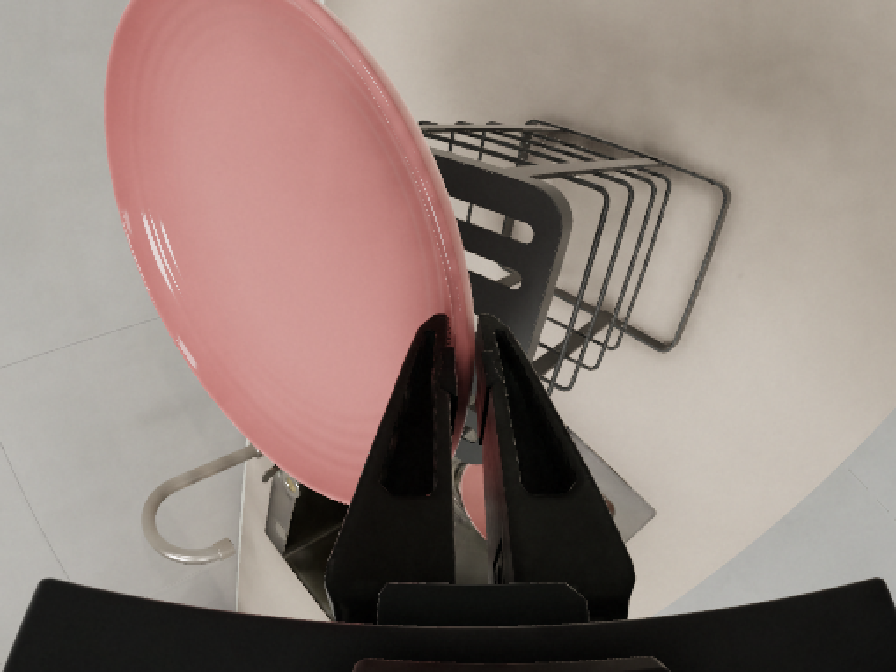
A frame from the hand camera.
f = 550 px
How far into the scene is the dark grey rack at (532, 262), counting from the camera?
Options: 17.3cm | 7.3cm | 11.2cm
=> 17.3cm
What left-right shift would put the TCP in line with the dark grey rack?
Options: 2.7cm right | 2.7cm left
=> 2.7cm right
